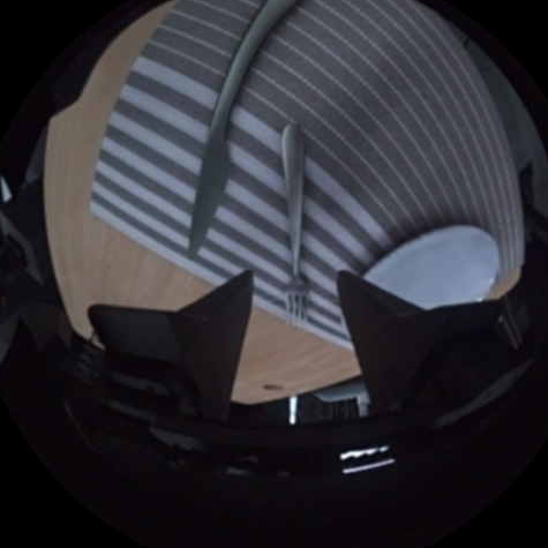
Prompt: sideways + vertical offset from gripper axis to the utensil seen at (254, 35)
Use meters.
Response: It's 0.022 meters to the left and 0.140 meters up.

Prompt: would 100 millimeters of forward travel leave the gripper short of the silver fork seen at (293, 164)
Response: Nope.

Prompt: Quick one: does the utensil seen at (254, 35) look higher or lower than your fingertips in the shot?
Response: In the shot, the utensil seen at (254, 35) appears higher than the fingertips.

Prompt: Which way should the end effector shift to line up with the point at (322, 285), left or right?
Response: Right!

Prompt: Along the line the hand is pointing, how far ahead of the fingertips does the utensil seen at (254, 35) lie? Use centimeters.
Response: I'd say 1.6 centimeters.

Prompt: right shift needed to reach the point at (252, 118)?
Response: Nope.

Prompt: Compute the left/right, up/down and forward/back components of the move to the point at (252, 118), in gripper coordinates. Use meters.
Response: The fingertips will meet the point at (252, 118) after a gripper-frame move of 0.025 meters to the left, 0.090 meters up and 0.039 meters forward.

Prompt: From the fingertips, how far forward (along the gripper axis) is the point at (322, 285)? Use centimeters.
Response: About 7.8 centimeters.

